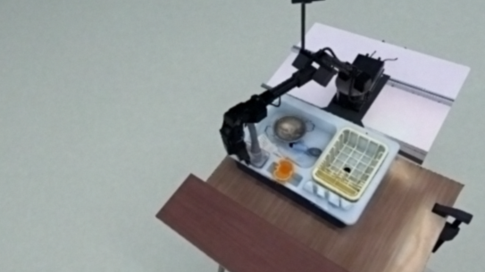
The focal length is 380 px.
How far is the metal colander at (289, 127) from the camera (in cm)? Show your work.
Actual size ≈ 8.8 cm
Opposite edges: (284, 141), (294, 115)
Apparent size = √((294 − 284)² + (141 − 115)²) = 28 px
Depth = focal length × actual size ÷ apparent size = 380 × 8.8 ÷ 28 = 119.4 cm
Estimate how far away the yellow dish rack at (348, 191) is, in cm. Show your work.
Actual size ≈ 13.2 cm
Opposite edges: (328, 148), (373, 176)
Apparent size = √((373 − 328)² + (176 − 148)²) = 53 px
Depth = focal length × actual size ÷ apparent size = 380 × 13.2 ÷ 53 = 94.6 cm
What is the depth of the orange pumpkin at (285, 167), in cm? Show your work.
Actual size ≈ 6.1 cm
Opposite edges: (279, 180), (289, 160)
Apparent size = √((289 − 279)² + (180 − 160)²) = 22 px
Depth = focal length × actual size ÷ apparent size = 380 × 6.1 ÷ 22 = 105.4 cm
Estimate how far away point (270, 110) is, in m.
1.164
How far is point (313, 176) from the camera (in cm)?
99.4
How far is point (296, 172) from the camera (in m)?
1.013
